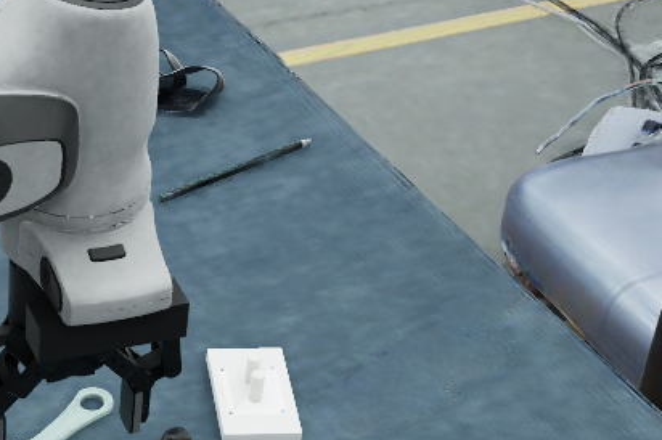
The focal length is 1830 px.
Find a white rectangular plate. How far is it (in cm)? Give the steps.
Position in the image: (240, 408)
Edges: (215, 403), (290, 388)
Span in pixels = √((290 - 215)² + (403 - 388)²) = 76 px
Actual span ≈ 6.2 cm
Distance = focal length × actual span / span in pixels = 1830 × 6.2 / 76 = 149.3 cm
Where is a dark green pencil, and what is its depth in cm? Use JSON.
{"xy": [172, 193], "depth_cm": 159.6}
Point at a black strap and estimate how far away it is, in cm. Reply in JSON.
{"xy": [183, 98], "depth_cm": 172.0}
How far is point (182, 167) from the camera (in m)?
1.640
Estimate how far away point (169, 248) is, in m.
1.546
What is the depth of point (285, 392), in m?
1.397
